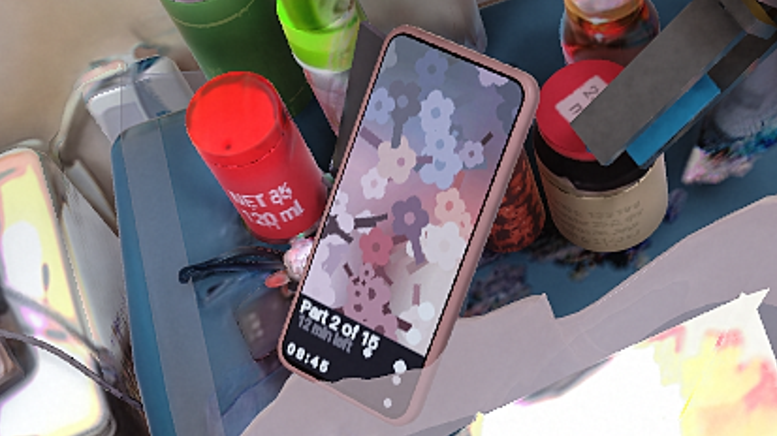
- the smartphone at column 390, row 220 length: 157 mm
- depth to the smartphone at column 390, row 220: 665 mm
